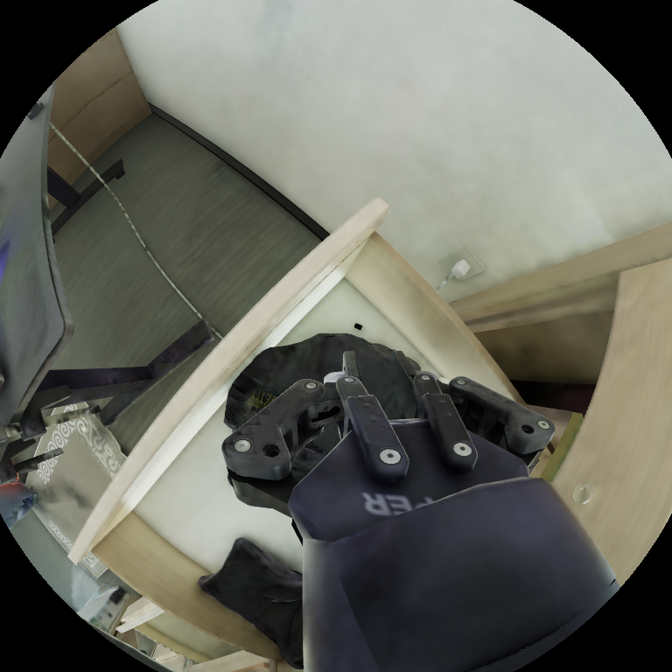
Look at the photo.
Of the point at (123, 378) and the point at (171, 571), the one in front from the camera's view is the point at (171, 571).
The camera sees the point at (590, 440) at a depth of 122 mm.
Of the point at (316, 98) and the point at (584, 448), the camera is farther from the point at (316, 98).
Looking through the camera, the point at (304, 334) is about 380 mm away.
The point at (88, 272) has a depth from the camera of 761 mm.
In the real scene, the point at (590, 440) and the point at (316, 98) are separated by 671 mm, point to point.
